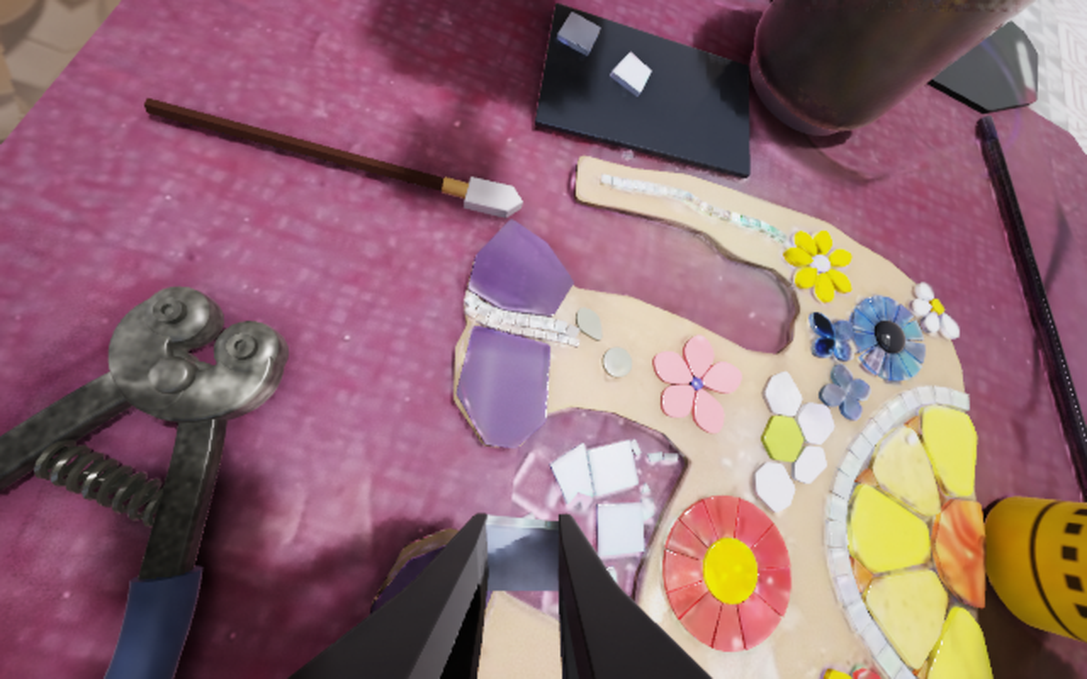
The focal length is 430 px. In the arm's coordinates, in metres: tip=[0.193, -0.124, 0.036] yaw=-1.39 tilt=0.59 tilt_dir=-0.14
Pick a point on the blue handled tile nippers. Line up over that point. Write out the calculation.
Blue handled tile nippers: pixel (152, 382)
Spot straight below the gripper: (493, 498)
Error right in the image: about -0.117 m
Error up in the image: about 0.041 m
Image right, in the arm's axes = (cos(yaw), sin(yaw)) = (cos(-1.39), sin(-1.39)) = (0.180, -0.984)
Image up, in the arm's axes = (-sin(yaw), cos(yaw)) = (0.984, 0.180)
Move = error right * image right + error up * image up = -0.117 * (0.180, -0.984) + 0.041 * (0.984, 0.180) = (0.019, 0.123) m
Goal = tip + move = (0.193, -0.124) + (0.019, 0.123) = (0.212, -0.001) m
Length of the move = sqrt(0.019^2 + 0.123^2) = 0.124 m
Lined up before the move (within 0.02 m)? 0.124 >= 0.02, so no
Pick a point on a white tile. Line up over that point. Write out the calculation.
White tile: pixel (634, 78)
Spot straight below the gripper: (493, 498)
Error right in the image: about 0.068 m
Error up in the image: about 0.212 m
Image right, in the arm's axes = (cos(yaw), sin(yaw)) = (cos(-1.39), sin(-1.39)) = (0.180, -0.984)
Image up, in the arm's axes = (-sin(yaw), cos(yaw)) = (0.984, 0.180)
Move = error right * image right + error up * image up = 0.068 * (0.180, -0.984) + 0.212 * (0.984, 0.180) = (0.221, -0.029) m
Goal = tip + move = (0.193, -0.124) + (0.221, -0.029) = (0.414, -0.153) m
Length of the move = sqrt(0.221^2 + (-0.029)^2) = 0.223 m
Lined up before the move (within 0.02 m)? 0.223 >= 0.02, so no
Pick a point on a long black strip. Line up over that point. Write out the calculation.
Long black strip: pixel (1079, 426)
Spot straight below the gripper: (493, 498)
Error right in the image: about 0.330 m
Error up in the image: about 0.033 m
Image right, in the arm's axes = (cos(yaw), sin(yaw)) = (cos(-1.39), sin(-1.39)) = (0.180, -0.984)
Image up, in the arm's axes = (-sin(yaw), cos(yaw)) = (0.984, 0.180)
Move = error right * image right + error up * image up = 0.330 * (0.180, -0.984) + 0.033 * (0.984, 0.180) = (0.092, -0.319) m
Goal = tip + move = (0.193, -0.124) + (0.092, -0.319) = (0.285, -0.443) m
Length of the move = sqrt(0.092^2 + (-0.319)^2) = 0.332 m
Lined up before the move (within 0.02 m)? 0.332 >= 0.02, so no
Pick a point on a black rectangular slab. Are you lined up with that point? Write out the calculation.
Black rectangular slab: pixel (692, 129)
Spot straight below the gripper: (493, 498)
Error right in the image: about 0.103 m
Error up in the image: about 0.190 m
Image right, in the arm's axes = (cos(yaw), sin(yaw)) = (cos(-1.39), sin(-1.39)) = (0.180, -0.984)
Image up, in the arm's axes = (-sin(yaw), cos(yaw)) = (0.984, 0.180)
Move = error right * image right + error up * image up = 0.103 * (0.180, -0.984) + 0.190 * (0.984, 0.180) = (0.205, -0.067) m
Goal = tip + move = (0.193, -0.124) + (0.205, -0.067) = (0.398, -0.191) m
Length of the move = sqrt(0.205^2 + (-0.067)^2) = 0.216 m
Lined up (within 0.02 m)? 0.216 >= 0.02, so no
